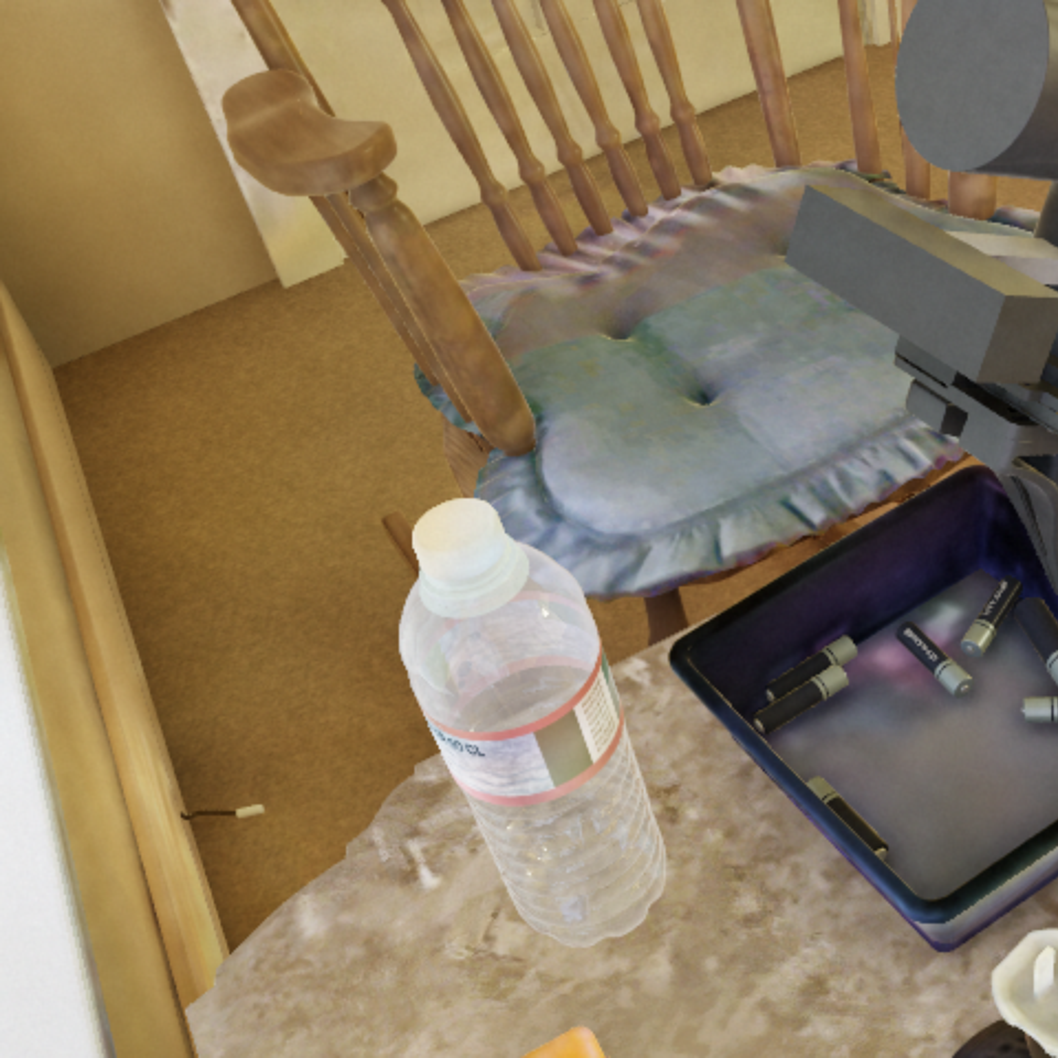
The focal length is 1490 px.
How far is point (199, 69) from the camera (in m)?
1.953
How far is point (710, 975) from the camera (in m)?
0.552
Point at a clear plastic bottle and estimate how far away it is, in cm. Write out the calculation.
Location: (571, 807)
Opposite edges: (454, 780), (623, 710)
Size in the image = sqrt((623 - 454)^2 + (780 - 710)^2) = 183 px
Actual size: about 6.2 cm
Depth = focal length * actual size / size in the image = 1490 * 6.2 / 183 = 50.5 cm
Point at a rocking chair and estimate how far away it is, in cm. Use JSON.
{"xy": [419, 298], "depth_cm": 89.5}
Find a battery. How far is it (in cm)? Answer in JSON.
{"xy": [1050, 638], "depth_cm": 61.7}
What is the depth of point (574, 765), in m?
0.499
